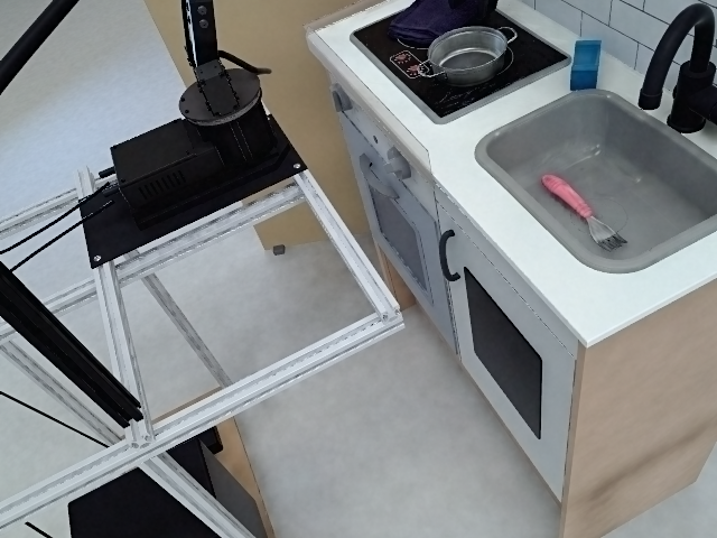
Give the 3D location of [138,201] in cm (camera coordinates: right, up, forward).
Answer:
(-25.7, 7.9, 72.2)

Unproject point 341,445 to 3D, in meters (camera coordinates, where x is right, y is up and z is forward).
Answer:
(-0.035, -0.354, 1.241)

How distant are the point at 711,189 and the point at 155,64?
2304mm

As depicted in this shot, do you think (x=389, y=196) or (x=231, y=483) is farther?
(x=231, y=483)

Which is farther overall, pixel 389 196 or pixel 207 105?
pixel 389 196

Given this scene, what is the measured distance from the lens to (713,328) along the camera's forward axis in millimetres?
638

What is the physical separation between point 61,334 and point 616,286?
459mm

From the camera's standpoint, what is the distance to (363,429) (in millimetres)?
1253

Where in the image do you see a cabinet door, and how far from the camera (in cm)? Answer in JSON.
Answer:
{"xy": [512, 381], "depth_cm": 79.3}

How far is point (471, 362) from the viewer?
96.7cm

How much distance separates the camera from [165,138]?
746mm

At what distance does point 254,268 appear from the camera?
161.2cm

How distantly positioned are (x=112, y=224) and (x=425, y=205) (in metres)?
0.39

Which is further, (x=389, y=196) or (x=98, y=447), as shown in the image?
(x=98, y=447)

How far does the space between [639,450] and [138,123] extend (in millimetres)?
1954

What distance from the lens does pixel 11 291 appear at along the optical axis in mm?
425

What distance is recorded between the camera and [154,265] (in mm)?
749

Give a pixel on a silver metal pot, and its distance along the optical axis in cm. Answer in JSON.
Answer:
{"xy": [462, 45], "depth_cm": 81.6}

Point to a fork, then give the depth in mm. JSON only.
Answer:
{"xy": [560, 187], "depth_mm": 698}

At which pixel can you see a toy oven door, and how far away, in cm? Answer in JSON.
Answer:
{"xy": [401, 247], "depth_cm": 104.8}

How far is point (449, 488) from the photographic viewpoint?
3.743 feet
